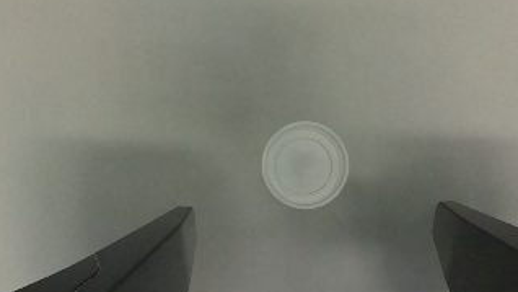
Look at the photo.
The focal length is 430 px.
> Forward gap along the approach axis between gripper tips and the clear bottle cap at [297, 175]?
Approximately 4.9 cm
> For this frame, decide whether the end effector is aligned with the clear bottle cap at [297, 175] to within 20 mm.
Yes
